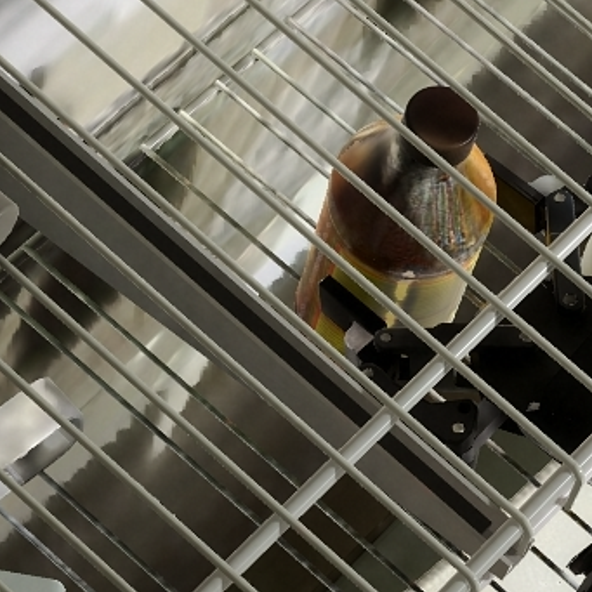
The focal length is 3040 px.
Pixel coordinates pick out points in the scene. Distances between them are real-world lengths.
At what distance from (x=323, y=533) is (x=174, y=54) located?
3.765ft

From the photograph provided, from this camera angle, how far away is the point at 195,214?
5.464ft

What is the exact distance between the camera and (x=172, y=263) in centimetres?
94.6

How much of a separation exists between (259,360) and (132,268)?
0.175ft

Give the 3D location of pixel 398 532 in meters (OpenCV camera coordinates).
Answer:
(0.089, 0.205, 2.635)

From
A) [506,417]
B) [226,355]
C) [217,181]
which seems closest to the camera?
[226,355]

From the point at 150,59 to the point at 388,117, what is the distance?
0.458 m

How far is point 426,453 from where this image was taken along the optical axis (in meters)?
0.933

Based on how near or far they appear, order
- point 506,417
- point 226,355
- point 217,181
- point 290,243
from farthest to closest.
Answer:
point 290,243, point 217,181, point 506,417, point 226,355

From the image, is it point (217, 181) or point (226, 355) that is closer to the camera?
point (226, 355)

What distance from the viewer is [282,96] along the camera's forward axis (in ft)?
5.381

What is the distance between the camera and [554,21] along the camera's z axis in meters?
2.061

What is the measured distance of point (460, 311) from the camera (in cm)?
255.3

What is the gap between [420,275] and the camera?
125.8 centimetres

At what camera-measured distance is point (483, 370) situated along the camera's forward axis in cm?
123.7

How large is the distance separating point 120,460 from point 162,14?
97.8 cm

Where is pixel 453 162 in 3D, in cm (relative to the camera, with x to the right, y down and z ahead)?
(6.3, -5.4, 121.7)

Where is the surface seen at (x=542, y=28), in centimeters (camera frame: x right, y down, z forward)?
(16.6, -18.0, 204.5)

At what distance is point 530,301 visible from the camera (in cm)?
125.5

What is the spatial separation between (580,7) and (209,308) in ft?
3.908

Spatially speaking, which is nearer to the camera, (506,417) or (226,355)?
(226,355)

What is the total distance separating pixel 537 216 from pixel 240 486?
1.044 m

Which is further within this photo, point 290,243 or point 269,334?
point 290,243
